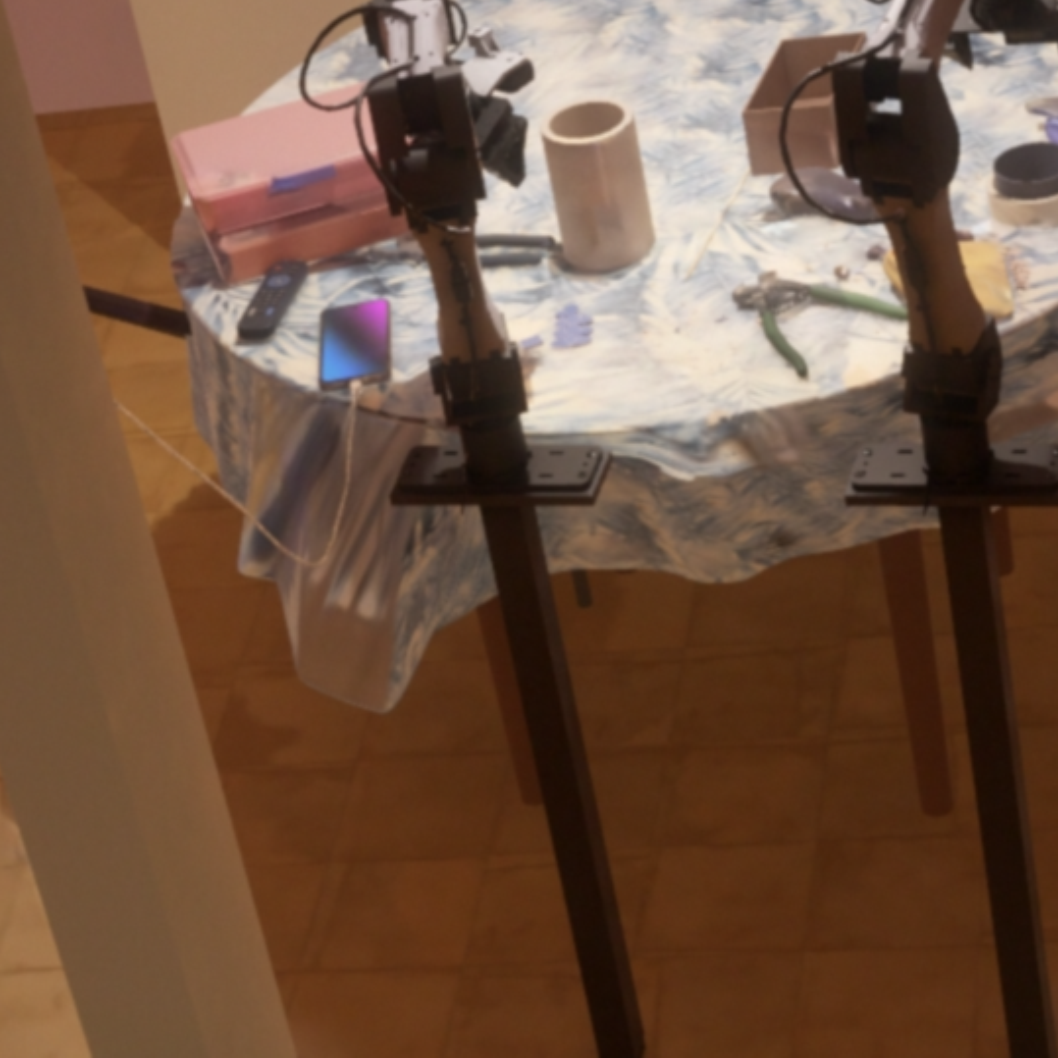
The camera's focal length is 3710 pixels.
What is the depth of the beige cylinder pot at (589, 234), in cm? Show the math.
Actual span ≈ 18.6 cm
Edge pixels: (582, 98), (613, 268)
Span in the image = √((613 - 582)² + (268 - 98)²) = 173 px
Depth = focal length · actual span / span in the image = 3710 · 18.6 / 173 = 398.9 cm
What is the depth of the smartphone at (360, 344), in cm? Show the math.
Actual span ≈ 8.1 cm
Edge pixels: (319, 344), (392, 344)
Span in the image = 392 - 319 = 73 px
Depth = focal length · actual span / span in the image = 3710 · 8.1 / 73 = 411.7 cm
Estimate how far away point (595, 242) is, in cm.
399.0
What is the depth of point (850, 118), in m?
3.28
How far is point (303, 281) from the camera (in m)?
4.09
